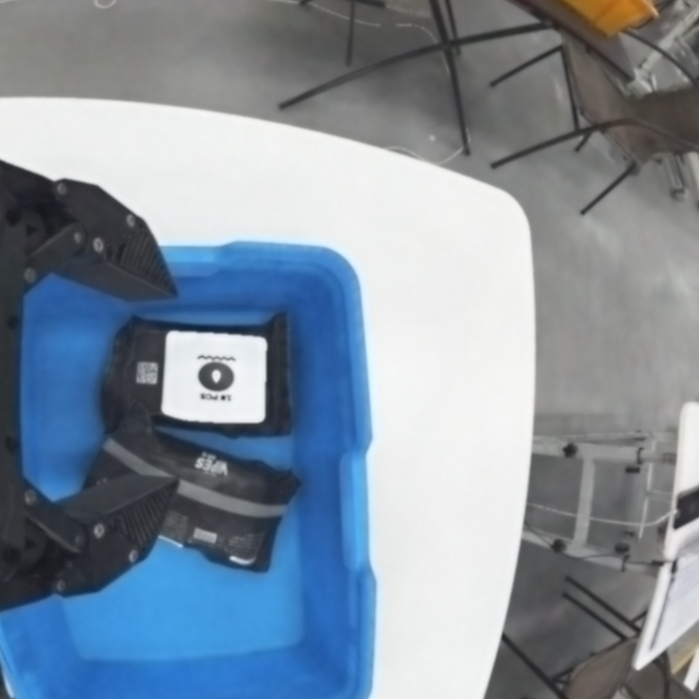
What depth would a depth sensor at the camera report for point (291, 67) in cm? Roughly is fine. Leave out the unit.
119
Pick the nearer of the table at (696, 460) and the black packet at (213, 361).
black packet
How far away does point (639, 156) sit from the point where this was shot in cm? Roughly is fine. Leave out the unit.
123
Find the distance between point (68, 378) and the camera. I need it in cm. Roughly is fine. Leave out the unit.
24
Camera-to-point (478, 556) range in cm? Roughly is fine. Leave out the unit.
36
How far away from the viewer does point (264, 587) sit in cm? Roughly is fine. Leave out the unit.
28
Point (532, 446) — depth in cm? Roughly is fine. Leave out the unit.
117
